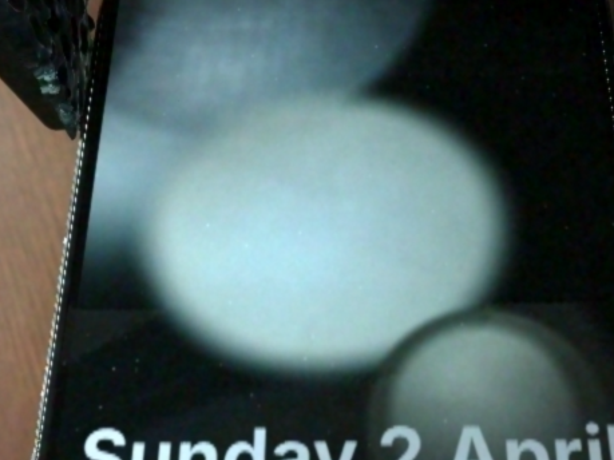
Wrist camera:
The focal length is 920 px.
deeper of point [206, 102] and point [234, 444]:
point [206, 102]
distance between point [583, 320] and point [206, 102]:
5.6 cm
larger camera distance point [583, 320] or point [154, 19]:
point [154, 19]
dist point [154, 19] to point [234, 444]:
6.1 cm
depth of point [210, 111]:
12.2 cm
